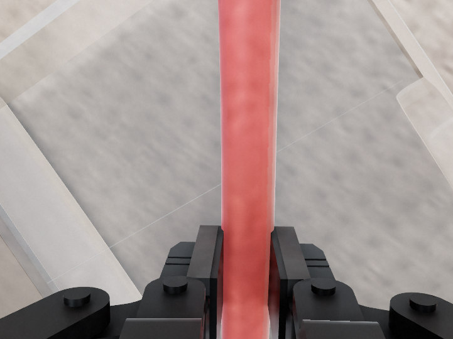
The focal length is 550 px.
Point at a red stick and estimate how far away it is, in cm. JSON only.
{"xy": [256, 195], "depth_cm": 13.9}
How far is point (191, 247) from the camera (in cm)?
14.5
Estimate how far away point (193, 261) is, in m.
0.126
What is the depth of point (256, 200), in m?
0.139
